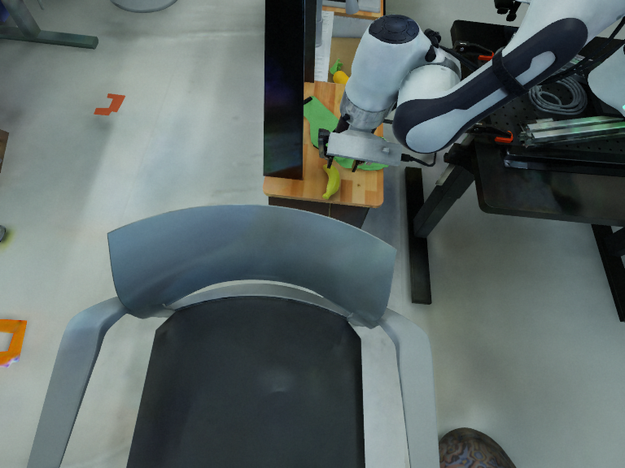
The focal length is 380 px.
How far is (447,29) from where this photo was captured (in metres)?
2.140

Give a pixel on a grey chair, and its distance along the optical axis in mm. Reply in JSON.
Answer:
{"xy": [211, 355], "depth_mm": 821}

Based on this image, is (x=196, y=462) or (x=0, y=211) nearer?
(x=196, y=462)

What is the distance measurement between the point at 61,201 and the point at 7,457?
2.869 feet

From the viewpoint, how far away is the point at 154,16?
78.76 inches

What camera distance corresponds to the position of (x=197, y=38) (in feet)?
6.401

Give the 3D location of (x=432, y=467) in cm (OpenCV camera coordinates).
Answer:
(19.1, 37.3, 60.2)

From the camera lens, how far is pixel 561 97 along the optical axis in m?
0.916

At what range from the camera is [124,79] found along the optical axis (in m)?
1.789

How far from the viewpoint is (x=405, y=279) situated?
1446 mm

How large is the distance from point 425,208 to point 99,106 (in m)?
1.494

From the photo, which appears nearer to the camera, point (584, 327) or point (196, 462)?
point (196, 462)

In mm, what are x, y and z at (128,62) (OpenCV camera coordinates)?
(-893, -834, 1838)

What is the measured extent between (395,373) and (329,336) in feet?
1.812

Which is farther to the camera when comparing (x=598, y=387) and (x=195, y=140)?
(x=195, y=140)

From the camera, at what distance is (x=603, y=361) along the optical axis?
4.472ft

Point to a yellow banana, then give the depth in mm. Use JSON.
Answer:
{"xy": [334, 179], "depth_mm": 896}

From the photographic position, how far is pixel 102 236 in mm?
1431

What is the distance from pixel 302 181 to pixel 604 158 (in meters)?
0.671
